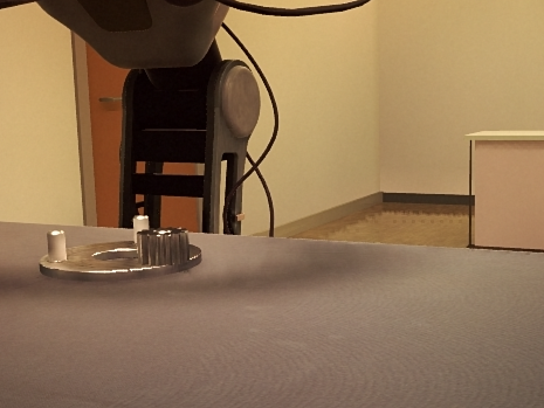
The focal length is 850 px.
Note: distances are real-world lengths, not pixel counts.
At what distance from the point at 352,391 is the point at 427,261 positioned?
31.4 centimetres

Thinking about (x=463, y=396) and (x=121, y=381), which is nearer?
(x=463, y=396)

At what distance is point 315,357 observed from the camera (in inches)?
18.12

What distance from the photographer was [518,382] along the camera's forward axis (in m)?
0.41

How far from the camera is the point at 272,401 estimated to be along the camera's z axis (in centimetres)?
39.6

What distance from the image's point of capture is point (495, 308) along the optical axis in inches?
21.61

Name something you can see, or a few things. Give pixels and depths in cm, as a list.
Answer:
- silver round plate (81, 262): 70.6 cm
- silver gear (171, 247): 67.9 cm

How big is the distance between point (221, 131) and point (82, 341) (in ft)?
2.40

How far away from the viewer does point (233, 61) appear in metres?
1.23

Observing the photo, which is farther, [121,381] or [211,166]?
[211,166]

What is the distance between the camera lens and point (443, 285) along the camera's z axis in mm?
615

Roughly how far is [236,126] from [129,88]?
177 mm

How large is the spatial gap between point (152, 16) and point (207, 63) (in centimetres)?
13.9

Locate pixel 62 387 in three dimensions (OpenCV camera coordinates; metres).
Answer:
(-0.105, 0.092, 0.426)

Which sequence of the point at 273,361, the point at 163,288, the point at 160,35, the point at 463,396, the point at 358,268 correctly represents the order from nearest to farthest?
the point at 463,396
the point at 273,361
the point at 163,288
the point at 358,268
the point at 160,35

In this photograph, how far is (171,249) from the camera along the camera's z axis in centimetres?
67.9

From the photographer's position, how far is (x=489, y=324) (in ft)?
1.68

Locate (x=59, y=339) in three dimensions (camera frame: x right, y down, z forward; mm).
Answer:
(-128, 82, 511)
